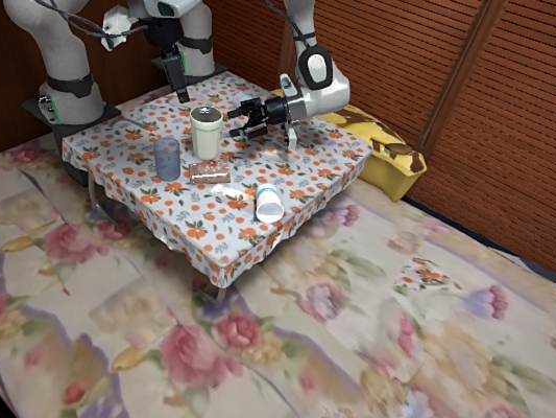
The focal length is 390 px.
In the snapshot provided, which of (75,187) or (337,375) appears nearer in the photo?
(337,375)

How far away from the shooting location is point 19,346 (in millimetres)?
924

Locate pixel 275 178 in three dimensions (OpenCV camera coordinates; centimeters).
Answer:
(-0.6, -8.8, 111.3)

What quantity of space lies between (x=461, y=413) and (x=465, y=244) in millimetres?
582

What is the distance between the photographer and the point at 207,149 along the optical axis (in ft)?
3.582

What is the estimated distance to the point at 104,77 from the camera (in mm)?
1687

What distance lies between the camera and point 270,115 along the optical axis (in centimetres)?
105.4

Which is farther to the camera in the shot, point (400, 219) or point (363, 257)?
point (400, 219)

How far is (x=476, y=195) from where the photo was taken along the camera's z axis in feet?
5.238

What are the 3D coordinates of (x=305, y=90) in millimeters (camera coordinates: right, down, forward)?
(72, -318, 1048)

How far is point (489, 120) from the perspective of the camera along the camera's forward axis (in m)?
1.428

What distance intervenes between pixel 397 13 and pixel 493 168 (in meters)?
0.690

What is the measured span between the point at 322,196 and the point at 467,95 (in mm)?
745

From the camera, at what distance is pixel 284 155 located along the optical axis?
47.16 inches

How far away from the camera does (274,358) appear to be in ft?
3.299

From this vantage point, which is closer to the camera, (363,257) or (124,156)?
(124,156)

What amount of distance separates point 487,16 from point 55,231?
1.532m
